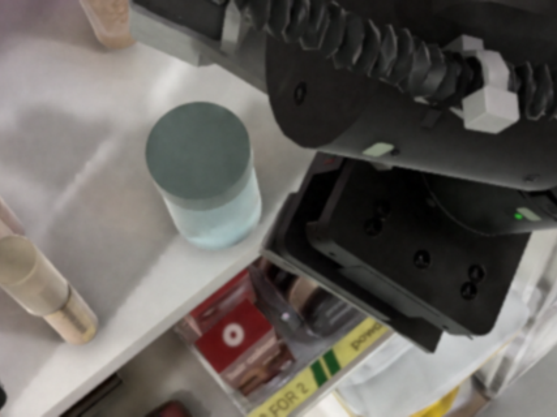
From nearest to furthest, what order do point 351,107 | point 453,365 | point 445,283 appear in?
point 351,107
point 445,283
point 453,365

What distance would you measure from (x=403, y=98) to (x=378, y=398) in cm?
91.0

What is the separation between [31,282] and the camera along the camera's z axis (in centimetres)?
42.8

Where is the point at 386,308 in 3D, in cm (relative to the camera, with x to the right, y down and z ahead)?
(3.3, 3.0, 36.3)

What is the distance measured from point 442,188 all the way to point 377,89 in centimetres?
11.4

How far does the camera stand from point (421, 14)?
0.696 ft

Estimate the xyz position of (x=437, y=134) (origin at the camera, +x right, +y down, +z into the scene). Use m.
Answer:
(0.031, -0.015, 0.235)

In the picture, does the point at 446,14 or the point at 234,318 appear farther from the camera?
the point at 234,318

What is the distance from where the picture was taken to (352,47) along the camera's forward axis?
0.650 feet

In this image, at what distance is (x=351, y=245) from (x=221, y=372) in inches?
19.01

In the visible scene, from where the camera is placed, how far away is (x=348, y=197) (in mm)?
336

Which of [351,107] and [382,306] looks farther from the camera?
[382,306]

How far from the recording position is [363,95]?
226mm

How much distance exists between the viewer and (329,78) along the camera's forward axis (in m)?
0.239

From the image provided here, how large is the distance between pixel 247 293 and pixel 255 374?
0.203 feet

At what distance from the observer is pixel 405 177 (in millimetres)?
343

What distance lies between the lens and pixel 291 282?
0.843m
